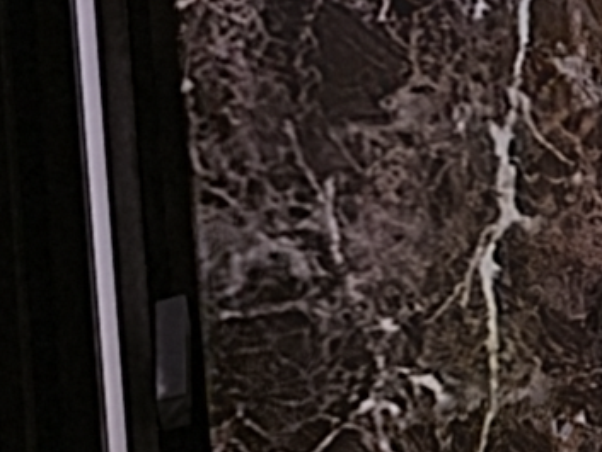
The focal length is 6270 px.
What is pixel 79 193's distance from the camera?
1.72 meters

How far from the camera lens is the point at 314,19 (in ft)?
9.64

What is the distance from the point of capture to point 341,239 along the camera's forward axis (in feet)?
9.42

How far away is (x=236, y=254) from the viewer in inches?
112.99

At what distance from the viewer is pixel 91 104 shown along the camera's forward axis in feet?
9.33

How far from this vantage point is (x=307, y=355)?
283.7 cm

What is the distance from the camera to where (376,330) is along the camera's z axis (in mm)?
2842

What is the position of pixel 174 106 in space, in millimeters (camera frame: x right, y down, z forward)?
(-59, -56, 2949)

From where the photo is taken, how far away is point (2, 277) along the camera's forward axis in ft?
5.58

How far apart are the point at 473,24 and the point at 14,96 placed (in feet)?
3.93

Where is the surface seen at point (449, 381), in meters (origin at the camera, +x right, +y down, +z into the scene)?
(0.067, 0.070, 2.824)

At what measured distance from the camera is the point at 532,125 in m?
2.90

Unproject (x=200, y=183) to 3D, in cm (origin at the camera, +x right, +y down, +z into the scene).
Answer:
(-4.6, -2.0, 289.3)
